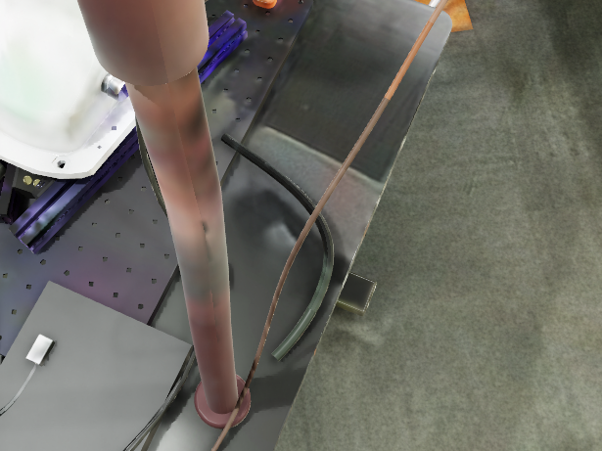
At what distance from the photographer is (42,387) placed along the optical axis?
686 millimetres

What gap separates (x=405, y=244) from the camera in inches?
62.65

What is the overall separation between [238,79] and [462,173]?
0.922 meters

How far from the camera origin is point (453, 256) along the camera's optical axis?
158.2 centimetres

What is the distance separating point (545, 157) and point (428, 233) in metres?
0.289

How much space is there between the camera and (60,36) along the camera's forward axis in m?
0.653

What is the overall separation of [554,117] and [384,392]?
66.0cm

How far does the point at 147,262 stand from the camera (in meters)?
0.735

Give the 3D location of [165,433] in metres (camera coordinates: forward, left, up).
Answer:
(0.693, 0.113, -0.174)

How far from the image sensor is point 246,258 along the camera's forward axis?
2.459 ft

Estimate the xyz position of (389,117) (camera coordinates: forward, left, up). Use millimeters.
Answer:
(801, -86, 105)

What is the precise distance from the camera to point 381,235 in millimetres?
1598

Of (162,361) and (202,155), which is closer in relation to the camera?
(202,155)

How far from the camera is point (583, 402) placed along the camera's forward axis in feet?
4.870

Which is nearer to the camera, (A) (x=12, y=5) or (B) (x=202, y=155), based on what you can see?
(B) (x=202, y=155)

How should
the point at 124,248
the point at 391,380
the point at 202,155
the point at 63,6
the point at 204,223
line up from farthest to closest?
1. the point at 391,380
2. the point at 124,248
3. the point at 63,6
4. the point at 204,223
5. the point at 202,155

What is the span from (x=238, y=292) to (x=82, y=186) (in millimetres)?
171
